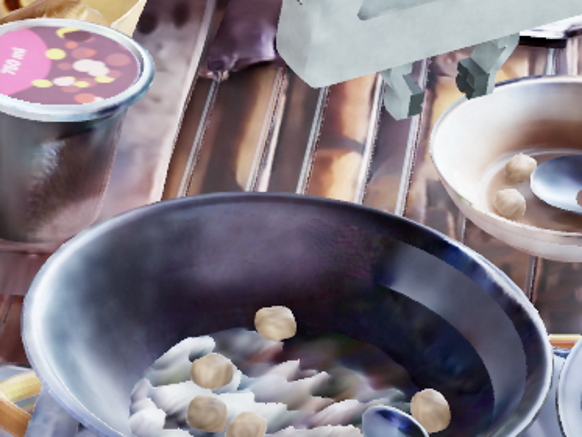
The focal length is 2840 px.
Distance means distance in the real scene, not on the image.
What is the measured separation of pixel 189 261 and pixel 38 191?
262mm

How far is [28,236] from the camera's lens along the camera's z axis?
1.818m

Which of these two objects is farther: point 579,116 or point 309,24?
point 579,116

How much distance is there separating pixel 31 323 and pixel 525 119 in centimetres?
61.1

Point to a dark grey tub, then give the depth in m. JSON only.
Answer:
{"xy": [50, 169], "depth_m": 1.785}

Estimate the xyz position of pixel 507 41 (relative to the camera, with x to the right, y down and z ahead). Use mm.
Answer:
(120, -98, 1567)

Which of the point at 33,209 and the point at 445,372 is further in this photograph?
the point at 33,209

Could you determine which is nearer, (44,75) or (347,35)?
(347,35)

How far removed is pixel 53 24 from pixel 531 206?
0.342 m

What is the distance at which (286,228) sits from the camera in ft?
5.159

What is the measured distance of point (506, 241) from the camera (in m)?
1.850

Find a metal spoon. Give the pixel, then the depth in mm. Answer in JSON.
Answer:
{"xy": [545, 178], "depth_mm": 1921}

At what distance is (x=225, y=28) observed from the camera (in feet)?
6.901

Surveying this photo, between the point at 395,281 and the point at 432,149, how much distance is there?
340mm

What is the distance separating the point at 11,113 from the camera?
1.757 metres

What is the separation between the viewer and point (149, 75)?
179.6cm

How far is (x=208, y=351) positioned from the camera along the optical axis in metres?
1.533

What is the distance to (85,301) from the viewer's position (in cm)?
150.6

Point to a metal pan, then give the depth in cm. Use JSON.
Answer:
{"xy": [493, 367], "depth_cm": 150.0}

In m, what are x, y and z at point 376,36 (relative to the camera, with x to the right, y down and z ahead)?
(0.045, -0.096, 1.502)
